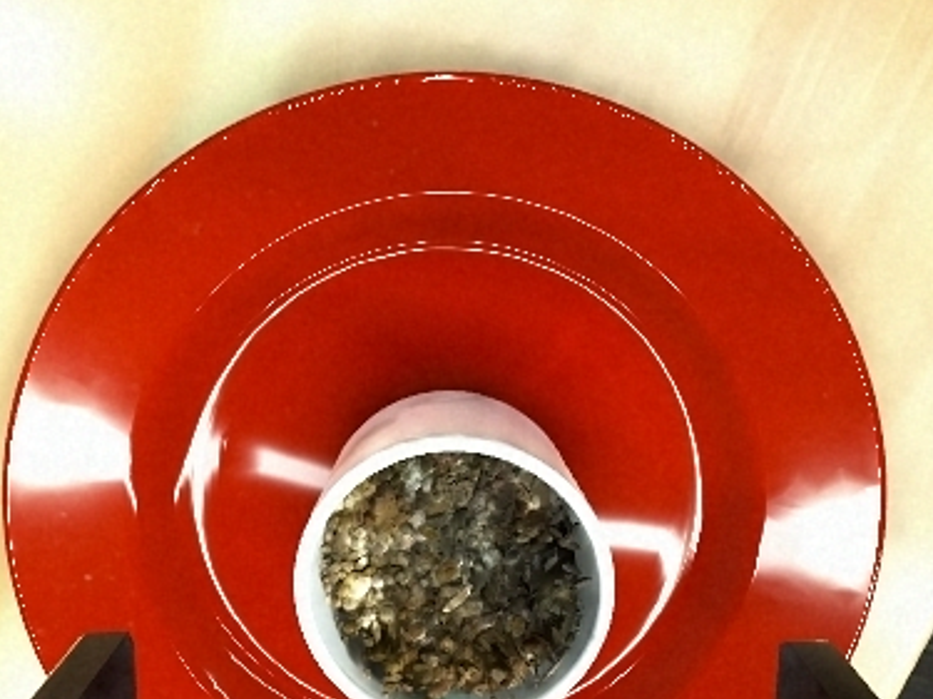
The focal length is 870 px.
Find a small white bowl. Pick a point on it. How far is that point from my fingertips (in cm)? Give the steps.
Where the fingertips would meet: at (454, 652), depth ≈ 12.9 cm
Small white bowl: at (401, 436), depth ≈ 22.1 cm
Ahead = object depth − fingertip depth = 22.1 − 12.9 = 9.2 cm
Right of the fingertips ≈ -1.2 cm
Down from the fingertips ≈ -2.0 cm
Straight-line distance = √(ahead² + right² + down²) = √(9.2² + (-1.2)² + (-2.0)²) = 9.5 cm
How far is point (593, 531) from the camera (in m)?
0.216
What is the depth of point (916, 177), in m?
0.262
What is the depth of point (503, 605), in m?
0.237
